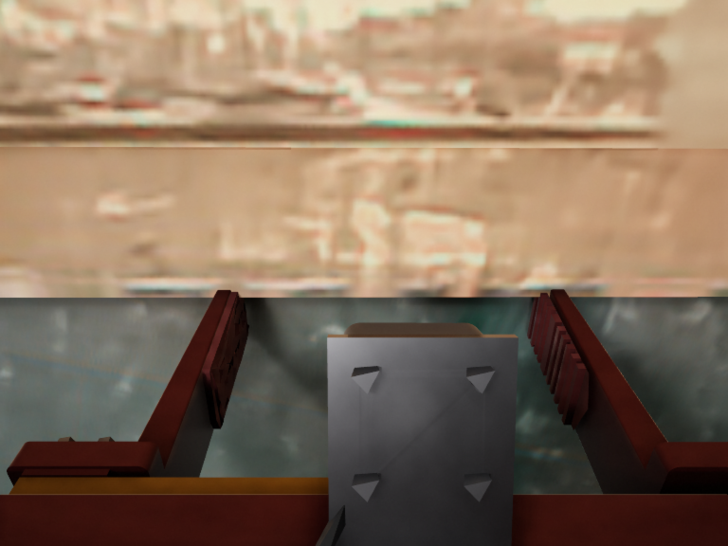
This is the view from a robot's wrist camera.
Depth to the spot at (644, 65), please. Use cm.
It's roughly 14.1 cm from the lens.
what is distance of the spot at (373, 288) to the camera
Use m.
It's about 0.171 m away.
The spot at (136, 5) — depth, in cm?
About 13.5 cm.
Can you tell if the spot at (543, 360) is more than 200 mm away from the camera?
No.
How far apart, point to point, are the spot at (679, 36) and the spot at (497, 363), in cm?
approx 11.0 cm
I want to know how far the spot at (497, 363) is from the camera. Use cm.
Looks like 7.9 cm.
